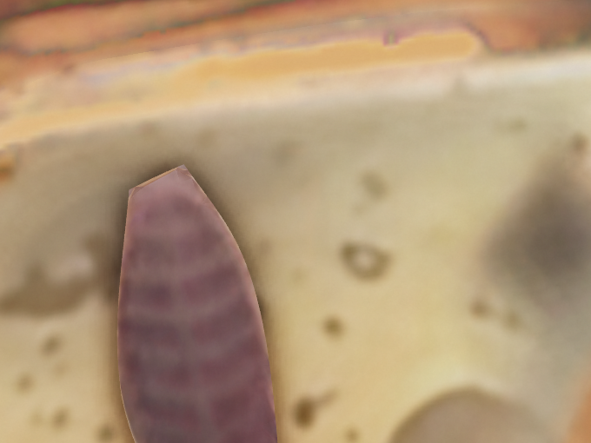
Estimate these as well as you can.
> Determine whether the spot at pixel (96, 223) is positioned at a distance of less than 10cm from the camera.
no
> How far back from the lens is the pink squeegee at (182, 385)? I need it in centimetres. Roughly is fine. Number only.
26
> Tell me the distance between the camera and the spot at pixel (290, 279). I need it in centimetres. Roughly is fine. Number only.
28
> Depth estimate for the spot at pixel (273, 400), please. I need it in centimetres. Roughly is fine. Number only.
27
